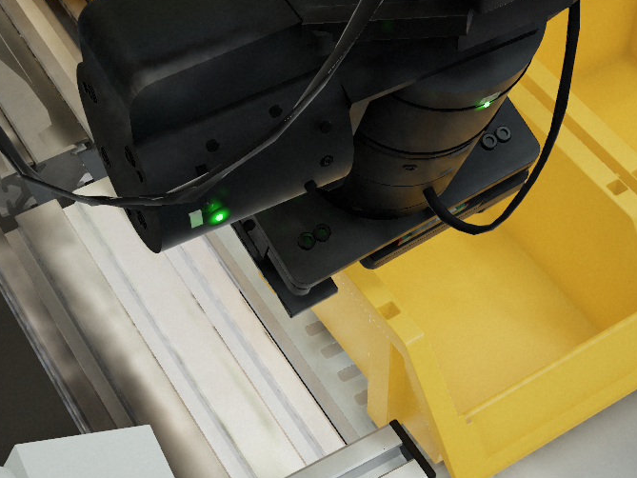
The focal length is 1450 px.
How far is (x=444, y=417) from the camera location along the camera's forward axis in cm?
55.2

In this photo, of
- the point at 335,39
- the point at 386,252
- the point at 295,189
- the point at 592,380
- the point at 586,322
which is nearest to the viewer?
the point at 335,39

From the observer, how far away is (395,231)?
1.604 feet

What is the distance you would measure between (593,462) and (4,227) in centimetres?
117.2

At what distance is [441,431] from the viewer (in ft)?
1.81

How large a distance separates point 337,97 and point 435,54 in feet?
0.10

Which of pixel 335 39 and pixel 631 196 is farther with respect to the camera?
pixel 631 196

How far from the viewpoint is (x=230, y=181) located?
0.38 meters

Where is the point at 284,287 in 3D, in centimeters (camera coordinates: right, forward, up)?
(-1.2, 50.6, -1.7)

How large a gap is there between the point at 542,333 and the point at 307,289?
7.29 inches

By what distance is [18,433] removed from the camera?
1495mm

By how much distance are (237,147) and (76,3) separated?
0.43 metres

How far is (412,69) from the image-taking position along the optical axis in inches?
15.32

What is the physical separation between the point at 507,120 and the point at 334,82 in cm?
13.9

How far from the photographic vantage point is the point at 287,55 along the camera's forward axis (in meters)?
0.37

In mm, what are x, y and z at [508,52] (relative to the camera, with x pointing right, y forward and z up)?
(52, 399, 51)

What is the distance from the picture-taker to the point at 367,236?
487mm

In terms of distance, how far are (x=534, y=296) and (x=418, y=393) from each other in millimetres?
119

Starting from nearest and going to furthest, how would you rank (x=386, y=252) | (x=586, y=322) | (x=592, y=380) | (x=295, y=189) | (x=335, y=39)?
1. (x=335, y=39)
2. (x=295, y=189)
3. (x=386, y=252)
4. (x=592, y=380)
5. (x=586, y=322)

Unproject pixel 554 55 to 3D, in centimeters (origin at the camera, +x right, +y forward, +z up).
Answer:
(11.6, 71.3, 9.0)

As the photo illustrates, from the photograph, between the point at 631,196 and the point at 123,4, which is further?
the point at 631,196

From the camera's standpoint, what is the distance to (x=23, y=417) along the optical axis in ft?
4.94

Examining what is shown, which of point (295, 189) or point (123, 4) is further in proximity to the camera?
point (295, 189)
